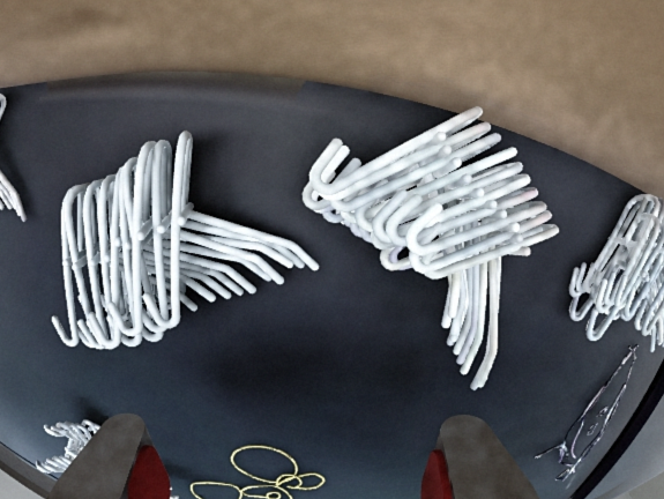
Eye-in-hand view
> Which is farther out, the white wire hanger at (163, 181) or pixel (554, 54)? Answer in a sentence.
Between pixel (554, 54) and the white wire hanger at (163, 181), the one that lies farther from the camera is the white wire hanger at (163, 181).
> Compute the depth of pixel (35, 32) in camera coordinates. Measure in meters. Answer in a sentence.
From the lens, pixel (35, 32) is about 0.055 m away.
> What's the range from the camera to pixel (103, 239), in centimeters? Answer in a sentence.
The camera sees pixel (103, 239) at a depth of 10.4 cm.
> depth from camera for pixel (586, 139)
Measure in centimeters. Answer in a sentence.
Pixel (586, 139) appears at a camera distance of 9.8 cm.
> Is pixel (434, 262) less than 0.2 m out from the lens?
Yes
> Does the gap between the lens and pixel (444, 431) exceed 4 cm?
Yes
